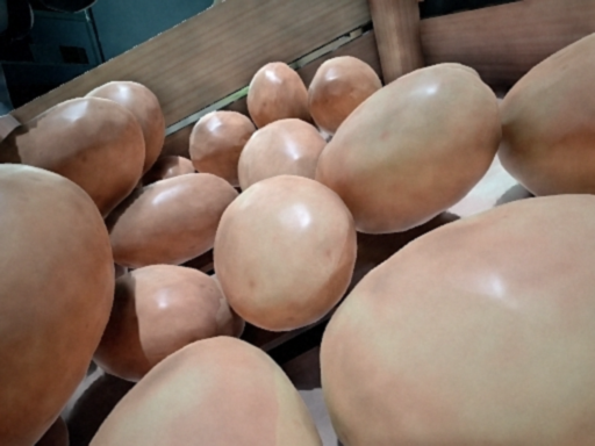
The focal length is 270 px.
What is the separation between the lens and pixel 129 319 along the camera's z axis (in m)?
0.095

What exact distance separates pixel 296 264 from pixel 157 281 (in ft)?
0.205

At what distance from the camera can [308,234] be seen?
79 mm

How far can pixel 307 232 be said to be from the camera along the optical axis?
0.079m

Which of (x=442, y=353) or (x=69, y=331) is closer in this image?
(x=442, y=353)

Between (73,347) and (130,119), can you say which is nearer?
(73,347)

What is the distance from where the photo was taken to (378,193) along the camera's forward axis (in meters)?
0.092

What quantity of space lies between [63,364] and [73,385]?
0.037 feet

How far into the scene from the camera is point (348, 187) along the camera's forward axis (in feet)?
0.320

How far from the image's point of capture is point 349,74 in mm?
174

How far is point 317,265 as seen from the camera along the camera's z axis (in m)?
0.078

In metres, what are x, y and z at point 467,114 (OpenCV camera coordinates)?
(0.047, -0.030, 0.074)

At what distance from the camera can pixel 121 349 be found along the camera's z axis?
0.093 meters

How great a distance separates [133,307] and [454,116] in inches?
4.77

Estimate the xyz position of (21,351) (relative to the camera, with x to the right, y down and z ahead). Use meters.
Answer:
(-0.062, 0.029, 0.061)

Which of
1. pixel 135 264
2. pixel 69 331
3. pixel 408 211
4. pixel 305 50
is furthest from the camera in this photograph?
pixel 305 50

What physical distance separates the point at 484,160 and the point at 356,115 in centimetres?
4.4
